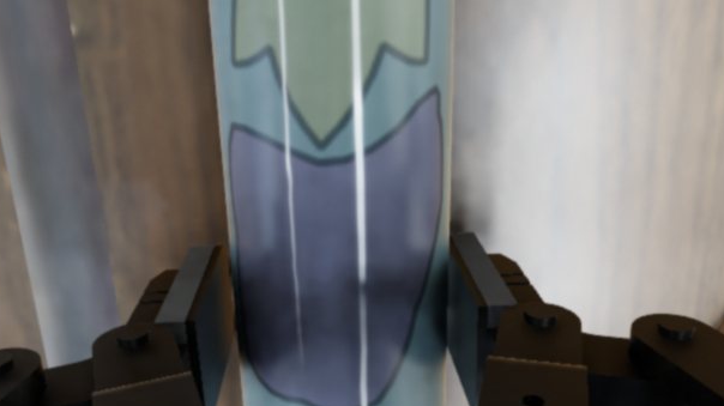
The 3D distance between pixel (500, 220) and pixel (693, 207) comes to 4.4 cm.
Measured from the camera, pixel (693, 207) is 16.8 cm away.
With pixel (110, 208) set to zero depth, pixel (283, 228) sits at -3.4 cm.
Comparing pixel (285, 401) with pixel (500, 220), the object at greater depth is pixel (500, 220).
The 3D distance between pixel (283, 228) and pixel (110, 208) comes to 5.4 cm.
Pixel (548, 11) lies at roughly 15.1 cm from the camera.
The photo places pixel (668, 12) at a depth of 15.3 cm.
